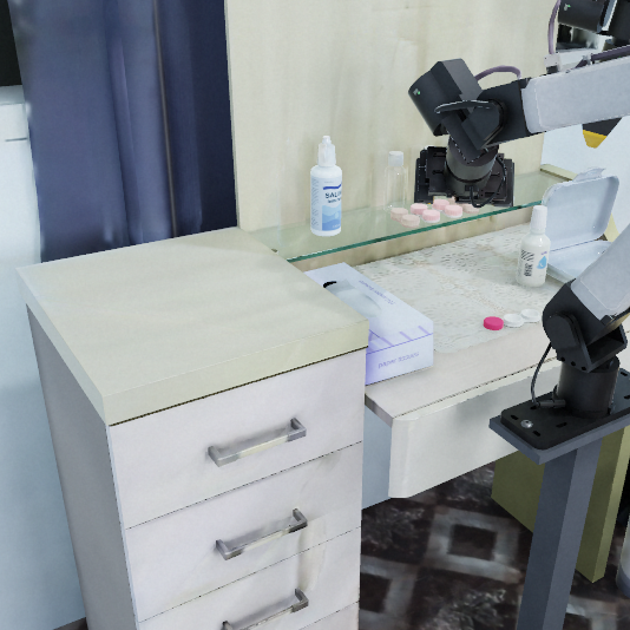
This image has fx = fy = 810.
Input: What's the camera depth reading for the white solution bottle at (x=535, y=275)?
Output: 123.0 centimeters
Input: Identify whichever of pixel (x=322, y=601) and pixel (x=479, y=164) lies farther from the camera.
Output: pixel (x=322, y=601)
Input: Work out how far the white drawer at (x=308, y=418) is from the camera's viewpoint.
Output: 94.2 centimeters
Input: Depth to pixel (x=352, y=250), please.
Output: 129.9 centimeters
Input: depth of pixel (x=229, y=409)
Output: 87.6 centimeters
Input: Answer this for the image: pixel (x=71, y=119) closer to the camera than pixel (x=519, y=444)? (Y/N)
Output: N
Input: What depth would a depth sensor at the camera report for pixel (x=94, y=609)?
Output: 121.5 centimeters
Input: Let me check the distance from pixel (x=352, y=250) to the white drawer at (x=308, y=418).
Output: 42.7 centimeters
